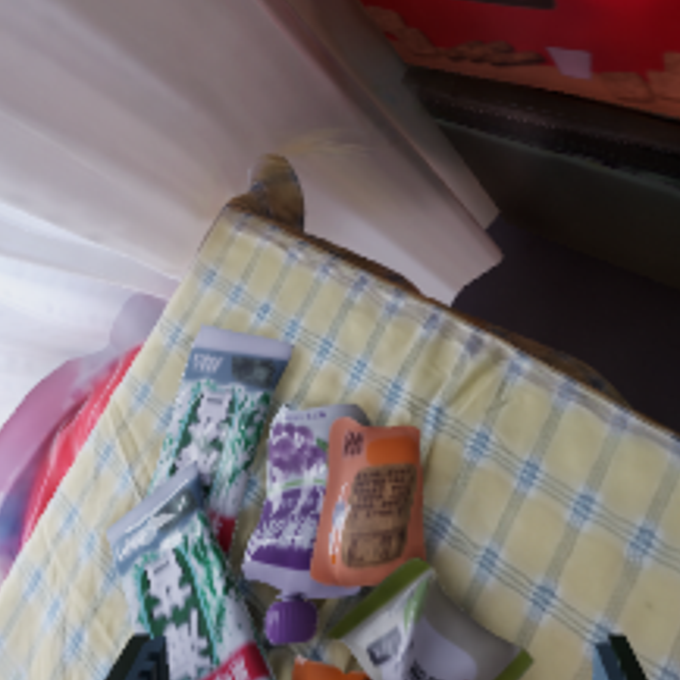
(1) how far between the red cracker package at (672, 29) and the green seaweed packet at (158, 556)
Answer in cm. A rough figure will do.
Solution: around 48 cm
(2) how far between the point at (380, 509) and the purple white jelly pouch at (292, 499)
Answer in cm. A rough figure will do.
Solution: around 6 cm
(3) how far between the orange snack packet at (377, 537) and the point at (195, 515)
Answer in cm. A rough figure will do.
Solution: around 12 cm
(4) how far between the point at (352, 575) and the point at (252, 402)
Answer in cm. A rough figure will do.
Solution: around 12 cm
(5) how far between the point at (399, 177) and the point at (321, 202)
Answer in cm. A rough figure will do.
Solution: around 9 cm
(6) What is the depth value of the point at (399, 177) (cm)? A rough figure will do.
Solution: around 66 cm
